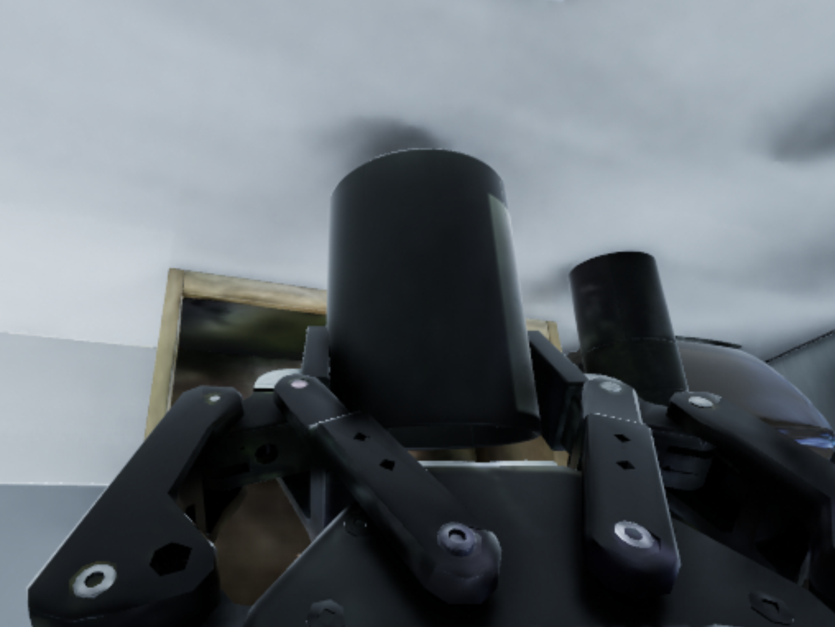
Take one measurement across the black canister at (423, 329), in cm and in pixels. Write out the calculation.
Real size ≈ 10.3 cm
Edges: (397, 151), (441, 449)
Size in the image = √((441 − 397)² + (449 − 151)²) = 301 px
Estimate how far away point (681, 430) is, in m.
0.115
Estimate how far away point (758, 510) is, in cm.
9.9
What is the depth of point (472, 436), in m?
0.174
